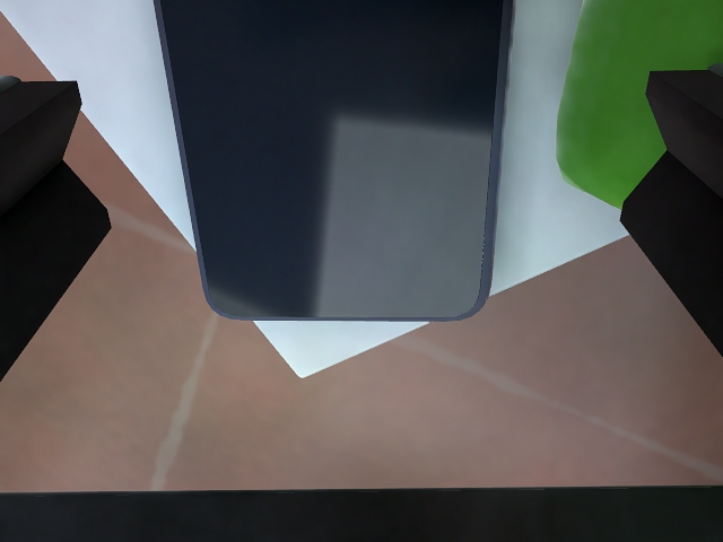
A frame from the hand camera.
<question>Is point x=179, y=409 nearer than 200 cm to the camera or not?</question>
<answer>Yes</answer>
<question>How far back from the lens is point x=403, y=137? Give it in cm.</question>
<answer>14.4 cm</answer>
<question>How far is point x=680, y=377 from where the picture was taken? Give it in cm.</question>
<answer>55.3 cm</answer>
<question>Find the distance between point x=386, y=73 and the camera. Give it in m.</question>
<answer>0.137 m</answer>
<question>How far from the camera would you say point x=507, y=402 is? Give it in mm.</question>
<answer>592 mm</answer>
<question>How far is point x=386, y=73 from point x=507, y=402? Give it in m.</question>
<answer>0.498 m</answer>
